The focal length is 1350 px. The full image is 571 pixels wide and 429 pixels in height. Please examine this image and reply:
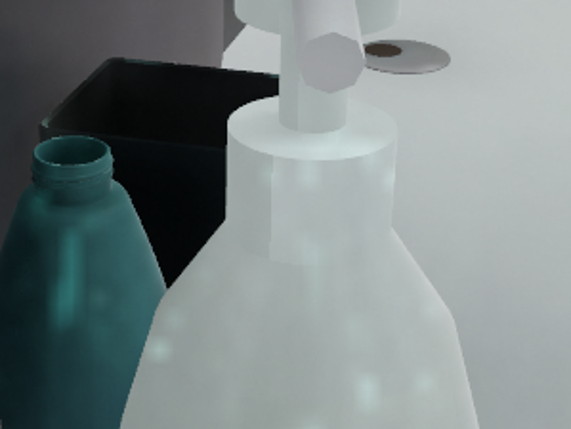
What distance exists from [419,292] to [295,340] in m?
0.027

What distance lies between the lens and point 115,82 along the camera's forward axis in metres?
0.603

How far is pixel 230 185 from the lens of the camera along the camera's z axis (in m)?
0.240

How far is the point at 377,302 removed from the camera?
0.238 m

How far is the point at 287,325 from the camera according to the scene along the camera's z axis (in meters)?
0.234

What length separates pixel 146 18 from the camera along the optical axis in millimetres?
694

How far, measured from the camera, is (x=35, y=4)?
54.8cm

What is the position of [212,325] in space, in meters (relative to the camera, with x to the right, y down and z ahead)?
(-0.013, 0.020, 0.239)

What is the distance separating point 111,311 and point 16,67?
0.143 meters

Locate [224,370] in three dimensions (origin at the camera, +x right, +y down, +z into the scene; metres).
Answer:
(-0.011, 0.027, 0.236)

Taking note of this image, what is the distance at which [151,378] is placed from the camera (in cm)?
25.0

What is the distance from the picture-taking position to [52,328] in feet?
1.431

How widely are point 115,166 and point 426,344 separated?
0.985 ft

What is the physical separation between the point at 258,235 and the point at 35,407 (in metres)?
0.229

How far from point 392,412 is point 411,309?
0.019 meters

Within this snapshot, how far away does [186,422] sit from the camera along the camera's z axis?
9.48 inches

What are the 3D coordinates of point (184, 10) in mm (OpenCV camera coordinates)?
(-57, -115, 760)

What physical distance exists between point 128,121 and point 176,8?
15.3cm
